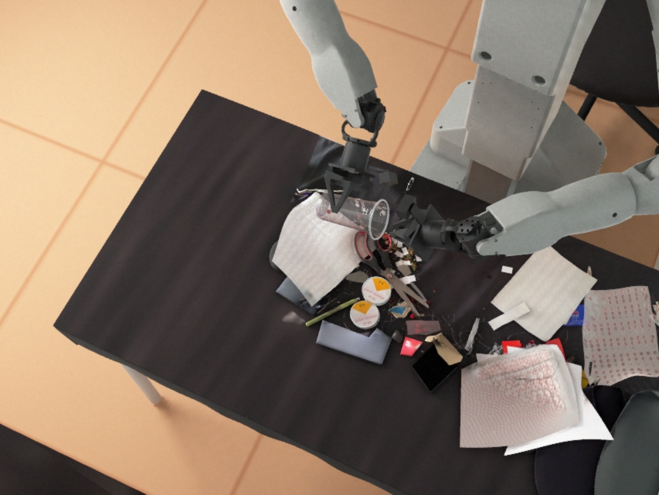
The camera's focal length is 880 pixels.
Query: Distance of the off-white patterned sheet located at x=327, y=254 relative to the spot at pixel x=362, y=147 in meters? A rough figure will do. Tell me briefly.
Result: Roughly 0.3 metres.
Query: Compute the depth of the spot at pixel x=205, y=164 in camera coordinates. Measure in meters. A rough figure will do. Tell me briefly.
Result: That's 2.1 metres.
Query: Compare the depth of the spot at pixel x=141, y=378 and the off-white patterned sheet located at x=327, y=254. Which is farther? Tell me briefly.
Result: The spot at pixel x=141, y=378.
